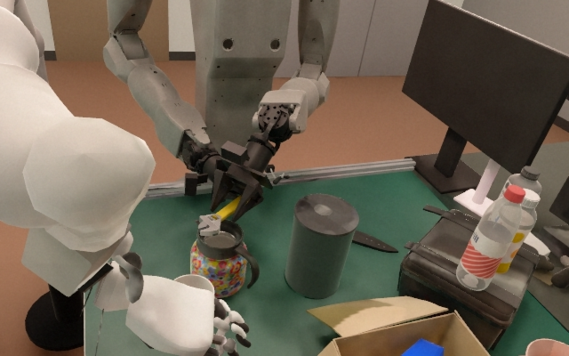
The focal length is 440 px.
Relative to the camera, the point at (363, 305) sits at a depth of eighty-four centimetres.
Along the camera's viewing axis, the dark grey cylinder at (306, 279) is ninety-one centimetres out.
Measured point to point, the point at (253, 307) and the dark grey cylinder at (306, 279) are twelve centimetres apart.
Between the clear plastic bottle at (496, 243) and the yellow adjustable wrench at (206, 229), the distance is fifty-one centimetres.
Of the yellow adjustable wrench at (206, 229) and the monitor at (472, 54), the one sitting further away is the monitor.
The camera depth at the clear plastic bottle at (496, 243) is seventy-eight centimetres.
The extra depth of the point at (181, 106) over the point at (169, 276) is sixteen centimetres.
